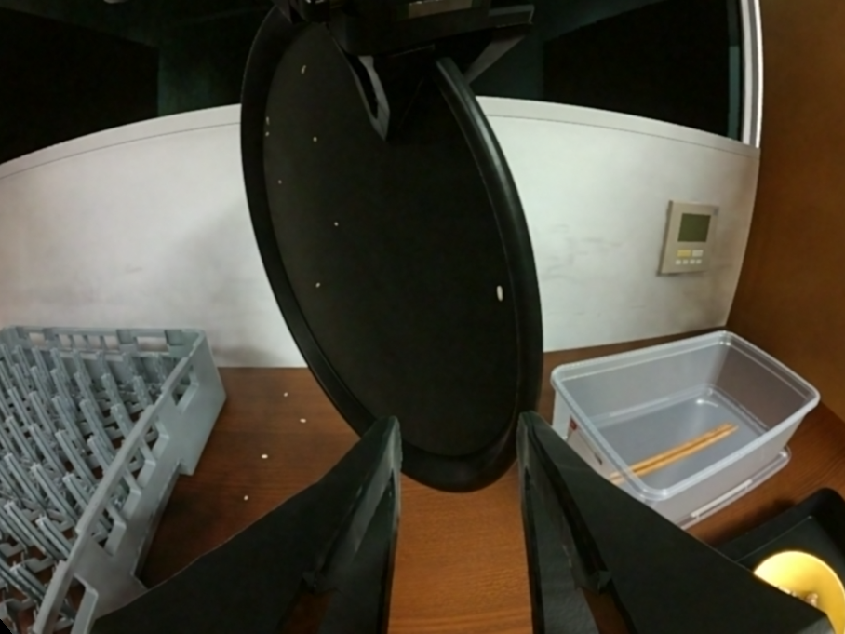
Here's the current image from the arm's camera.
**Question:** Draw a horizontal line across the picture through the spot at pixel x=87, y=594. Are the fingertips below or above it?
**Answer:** Above.

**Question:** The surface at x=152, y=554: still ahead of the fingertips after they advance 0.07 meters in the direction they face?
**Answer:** No.

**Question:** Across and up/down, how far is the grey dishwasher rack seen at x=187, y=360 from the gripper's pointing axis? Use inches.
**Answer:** Left 12 inches and down 6 inches.

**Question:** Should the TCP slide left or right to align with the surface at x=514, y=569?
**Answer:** Right.

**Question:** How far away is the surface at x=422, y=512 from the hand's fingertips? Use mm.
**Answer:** 297 millimeters.

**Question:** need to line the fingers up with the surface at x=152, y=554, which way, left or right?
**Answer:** Left.

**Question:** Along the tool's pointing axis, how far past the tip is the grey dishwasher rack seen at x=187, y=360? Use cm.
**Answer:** 23 centimeters.

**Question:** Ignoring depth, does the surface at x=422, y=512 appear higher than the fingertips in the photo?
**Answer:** No.

